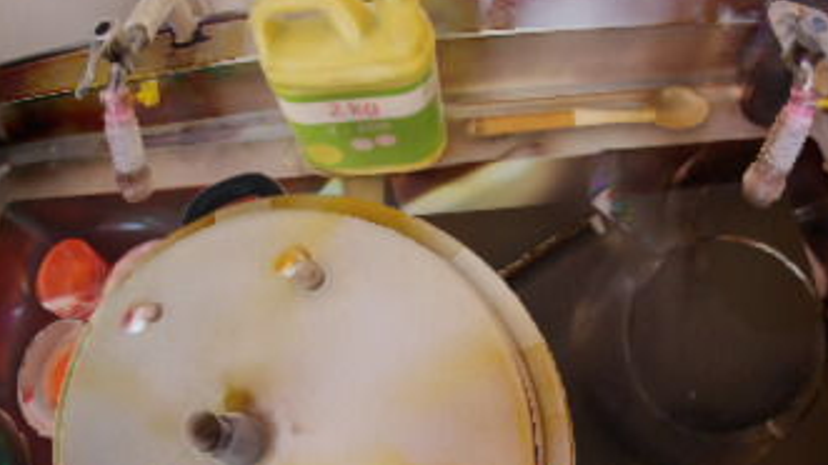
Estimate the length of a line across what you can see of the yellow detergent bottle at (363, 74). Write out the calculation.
Real size ≈ 14.5 cm
Edges: (273, 90), (437, 62)
Apparent size = √((437 - 273)² + (90 - 62)²) = 166 px
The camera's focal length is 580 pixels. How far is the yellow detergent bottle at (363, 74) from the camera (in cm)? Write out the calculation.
Depth = focal length · real size / apparent size = 580 · 14.5 / 166 = 50.7 cm
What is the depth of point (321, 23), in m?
0.469
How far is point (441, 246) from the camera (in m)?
0.324
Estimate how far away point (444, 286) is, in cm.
29.5
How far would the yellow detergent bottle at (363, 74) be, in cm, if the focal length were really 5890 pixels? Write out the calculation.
Depth = focal length · real size / apparent size = 5890 · 14.5 / 166 = 514.5 cm
